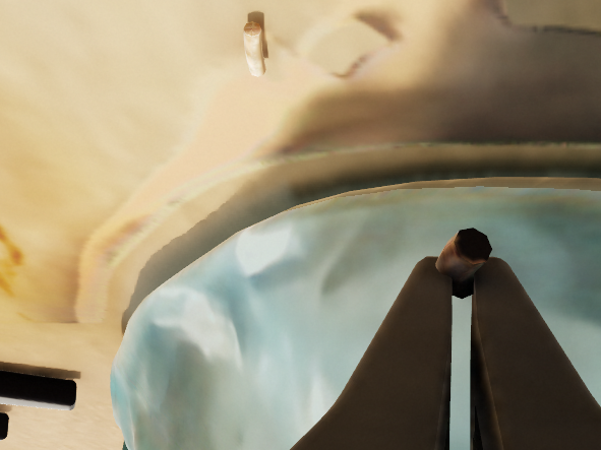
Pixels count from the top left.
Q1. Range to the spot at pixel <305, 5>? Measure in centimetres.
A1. Roughly 11.6 centimetres.

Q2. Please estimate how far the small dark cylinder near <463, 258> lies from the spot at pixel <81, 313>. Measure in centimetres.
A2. Somewhere around 12.7 centimetres.

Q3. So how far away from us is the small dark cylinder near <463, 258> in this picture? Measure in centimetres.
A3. Looks like 10.2 centimetres.

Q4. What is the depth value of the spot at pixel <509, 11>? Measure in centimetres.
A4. It's about 11.4 centimetres away.

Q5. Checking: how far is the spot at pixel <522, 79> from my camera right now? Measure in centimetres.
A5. It's 12.7 centimetres away.

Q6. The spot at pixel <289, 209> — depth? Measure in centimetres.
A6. Approximately 15.9 centimetres.

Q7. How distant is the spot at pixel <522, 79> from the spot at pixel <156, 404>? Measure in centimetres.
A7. I get 8.9 centimetres.

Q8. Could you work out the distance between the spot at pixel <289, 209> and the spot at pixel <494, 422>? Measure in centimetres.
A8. roughly 8.1 centimetres

